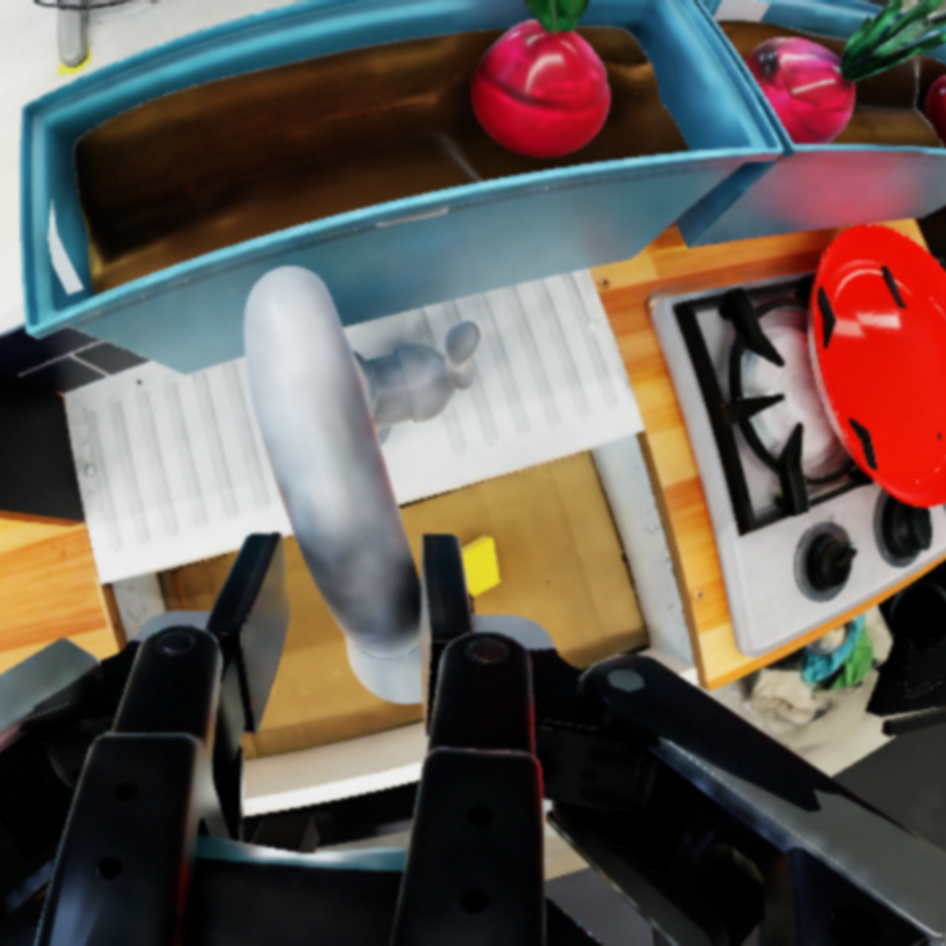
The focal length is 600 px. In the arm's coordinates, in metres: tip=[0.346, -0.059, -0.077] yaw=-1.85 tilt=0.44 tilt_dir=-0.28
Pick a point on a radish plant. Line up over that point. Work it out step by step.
Radish plant: at (540, 105)
Going straight down, the gripper lands at: (355, 571)
Gap right in the picture ≈ 0.058 m
Gap up in the picture ≈ 0.151 m
Picture right, in the arm's axes = (cos(yaw), sin(yaw)) = (cos(-1.85), sin(-1.85)) = (-0.276, -0.961)
Picture up, in the arm's axes = (-sin(yaw), cos(yaw)) = (0.961, -0.276)
Move = gap right × picture right + gap up × picture up = 0.058 × (-0.276, -0.961) + 0.151 × (0.961, -0.276) = (0.129, -0.097) m
Target = tip + move = (0.346, -0.059) + (0.129, -0.097) = (0.475, -0.156) m
Distance to move = √(0.129² + (-0.097)²) = 0.161 m
Lined up before the move (within 0.02 m)? 0.161 ≥ 0.02, so no
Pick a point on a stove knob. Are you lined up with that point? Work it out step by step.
Stove knob: at (915, 535)
Going straight down, the gripper lands at: (355, 571)
Gap right in the picture ≈ 0.338 m
Gap up in the picture ≈ -0.005 m (measured parallel to the ground, though from here the point appears above the landing spot)
Picture right, in the arm's axes = (cos(yaw), sin(yaw)) = (cos(-1.85), sin(-1.85)) = (-0.276, -0.961)
Picture up, in the arm's axes = (-sin(yaw), cos(yaw)) = (0.961, -0.276)
Move = gap right × picture right + gap up × picture up = 0.338 × (-0.276, -0.961) + (-0.005) × (0.961, -0.276) = (-0.098, -0.323) m
Target = tip + move = (0.346, -0.059) + (-0.098, -0.323) = (0.248, -0.382) m
Distance to move = √((-0.098)² + (-0.323)²) = 0.338 m
Lined up (within 0.02 m)? 0.338 ≥ 0.02, so no
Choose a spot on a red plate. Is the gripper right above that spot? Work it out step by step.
Red plate: at (879, 375)
Going straight down, the gripper lands at: (355, 571)
Gap right in the picture ≈ 0.308 m
Gap up in the picture ≈ 0.095 m
Picture right, in the arm's axes = (cos(yaw), sin(yaw)) = (cos(-1.85), sin(-1.85)) = (-0.276, -0.961)
Picture up, in the arm's axes = (-sin(yaw), cos(yaw)) = (0.961, -0.276)
Move = gap right × picture right + gap up × picture up = 0.308 × (-0.276, -0.961) + 0.095 × (0.961, -0.276) = (0.006, -0.322) m
Target = tip + move = (0.346, -0.059) + (0.006, -0.322) = (0.352, -0.381) m
Distance to move = √(0.006² + (-0.322)²) = 0.322 m
Lined up (within 0.02 m)? 0.322 ≥ 0.02, so no
